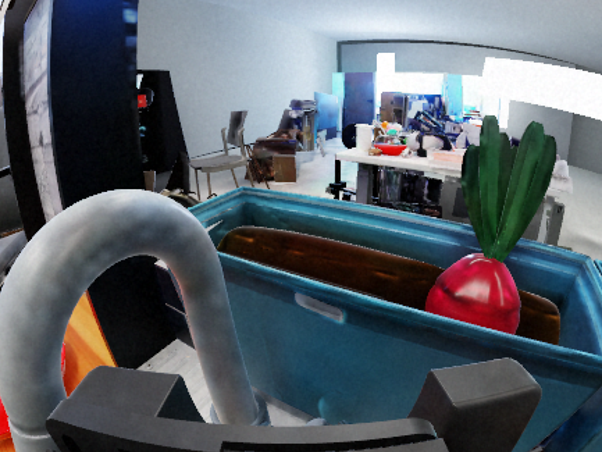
The toy radish at (477, 283) lies roughly 111 millimetres from the fingertips.
Lining my fingers up with the spot at pixel (324, 200) takes a sideways move of 16 millimetres right.
Given the spot at pixel (383, 273) and the spot at pixel (299, 334), the closer one to the gripper is the spot at pixel (299, 334).
For the jaws to point directly at the spot at pixel (324, 200), the camera frame direction is up.
The spot at pixel (324, 200) has a depth from the camera of 217 millimetres.
